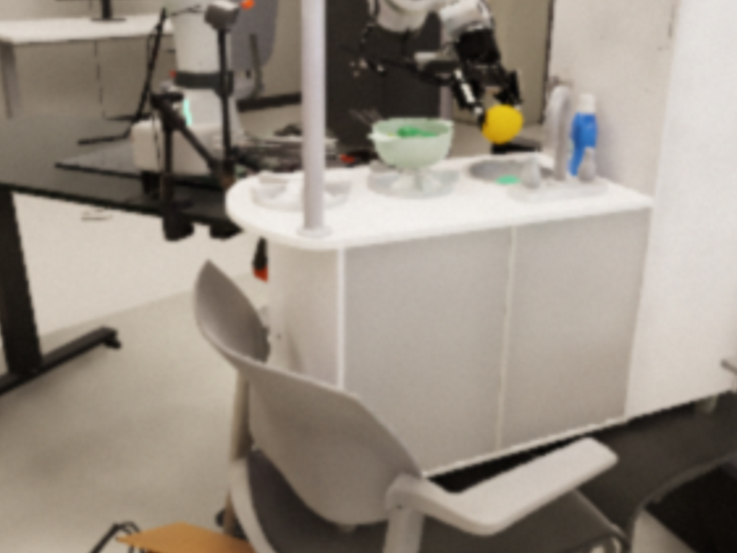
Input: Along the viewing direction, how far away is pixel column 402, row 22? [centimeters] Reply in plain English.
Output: Roughly 143 cm.
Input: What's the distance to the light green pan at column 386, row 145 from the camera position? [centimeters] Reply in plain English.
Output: The camera is 119 cm from the light green pan at column 386, row 145.
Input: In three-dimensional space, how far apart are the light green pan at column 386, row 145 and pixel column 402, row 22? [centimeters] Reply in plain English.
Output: About 35 cm apart.
